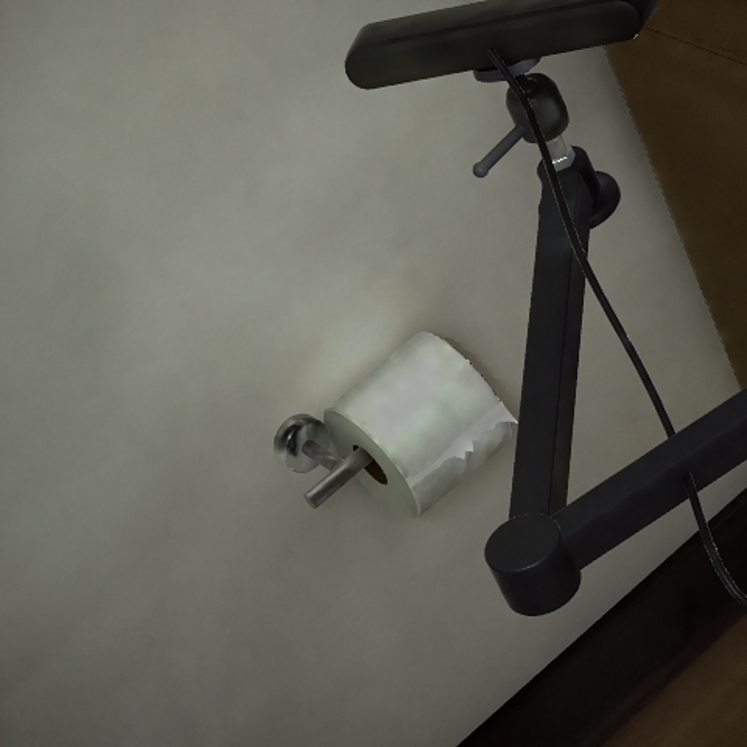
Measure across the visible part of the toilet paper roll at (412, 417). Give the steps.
Real size ~ 11.8 cm
Endpoints: (373, 370), (463, 479)
Apparent size = sqrt((463 - 373)**2 + (479 - 370)**2) = 141 px
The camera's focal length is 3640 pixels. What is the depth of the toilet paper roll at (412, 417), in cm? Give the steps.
Distance from the camera = focal length * real size / apparent size = 3640 * 11.8 / 141 = 304.6 cm
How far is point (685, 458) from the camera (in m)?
1.790
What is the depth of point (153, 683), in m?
3.064
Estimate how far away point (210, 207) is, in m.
2.934
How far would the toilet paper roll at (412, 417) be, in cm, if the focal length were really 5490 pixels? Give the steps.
Distance from the camera = focal length * real size / apparent size = 5490 * 11.8 / 141 = 459.4 cm
